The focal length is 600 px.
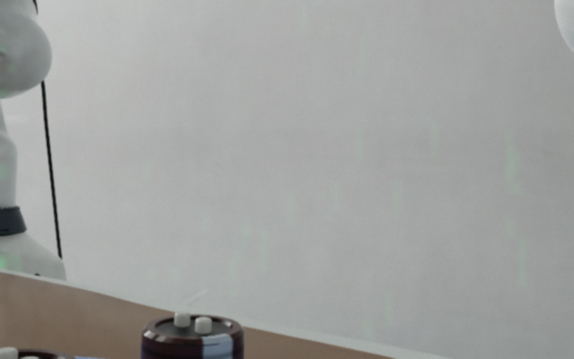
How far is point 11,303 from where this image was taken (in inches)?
15.84

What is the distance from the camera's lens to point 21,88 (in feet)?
2.366

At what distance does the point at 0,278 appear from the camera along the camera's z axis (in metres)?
0.492

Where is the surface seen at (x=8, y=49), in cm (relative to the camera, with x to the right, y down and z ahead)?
(-32.3, -15.0, 69.0)

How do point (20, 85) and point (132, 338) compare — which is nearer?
point (132, 338)

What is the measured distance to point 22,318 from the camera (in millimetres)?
367

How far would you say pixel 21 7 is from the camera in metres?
0.735

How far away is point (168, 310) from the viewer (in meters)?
0.413

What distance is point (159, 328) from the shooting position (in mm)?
172

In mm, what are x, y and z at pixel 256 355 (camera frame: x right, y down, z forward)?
(-16, 93, 314)

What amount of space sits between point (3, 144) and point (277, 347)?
1.930 feet

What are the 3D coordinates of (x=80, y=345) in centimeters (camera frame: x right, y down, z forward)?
(-11.0, 8.9, 31.7)

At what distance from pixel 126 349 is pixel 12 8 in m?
0.558

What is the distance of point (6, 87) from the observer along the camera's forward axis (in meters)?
0.709

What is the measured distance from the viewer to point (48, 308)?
396 millimetres

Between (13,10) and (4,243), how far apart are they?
29.3 cm

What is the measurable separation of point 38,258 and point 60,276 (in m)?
0.055

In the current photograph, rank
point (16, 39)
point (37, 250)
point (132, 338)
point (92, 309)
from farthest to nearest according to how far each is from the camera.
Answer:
point (37, 250) → point (16, 39) → point (92, 309) → point (132, 338)

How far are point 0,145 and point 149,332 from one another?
2.273ft

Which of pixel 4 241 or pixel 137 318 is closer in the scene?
pixel 137 318

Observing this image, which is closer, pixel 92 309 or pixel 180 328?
pixel 180 328

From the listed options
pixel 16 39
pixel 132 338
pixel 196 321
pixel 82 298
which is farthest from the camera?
pixel 16 39

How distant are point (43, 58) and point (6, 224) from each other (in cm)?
22.0
